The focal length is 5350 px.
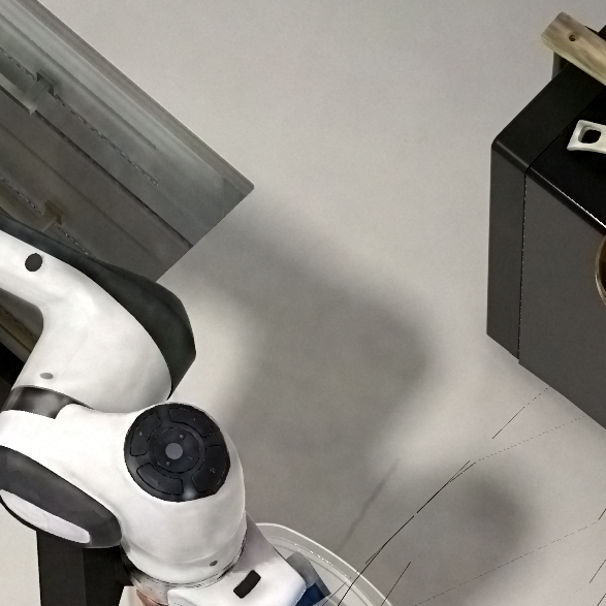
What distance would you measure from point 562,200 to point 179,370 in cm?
29.7

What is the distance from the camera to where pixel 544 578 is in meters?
3.92

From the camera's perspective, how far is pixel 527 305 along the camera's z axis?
12.727 feet

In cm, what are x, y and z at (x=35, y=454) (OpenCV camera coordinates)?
(-17.8, 10.1, 355.5)

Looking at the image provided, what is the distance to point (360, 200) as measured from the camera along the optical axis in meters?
4.05

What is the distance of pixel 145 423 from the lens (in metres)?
3.52

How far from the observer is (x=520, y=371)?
399.4cm

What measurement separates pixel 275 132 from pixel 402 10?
0.14 meters

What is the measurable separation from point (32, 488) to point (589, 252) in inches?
17.46

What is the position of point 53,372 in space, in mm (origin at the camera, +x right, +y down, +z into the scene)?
(-167, 46, 3579)

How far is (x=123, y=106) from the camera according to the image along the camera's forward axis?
418.6 cm

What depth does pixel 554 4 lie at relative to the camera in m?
4.13

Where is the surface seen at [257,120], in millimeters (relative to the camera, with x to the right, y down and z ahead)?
(-35, -140, 4082)

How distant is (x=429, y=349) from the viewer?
400.1 cm

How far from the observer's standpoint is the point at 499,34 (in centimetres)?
411.6
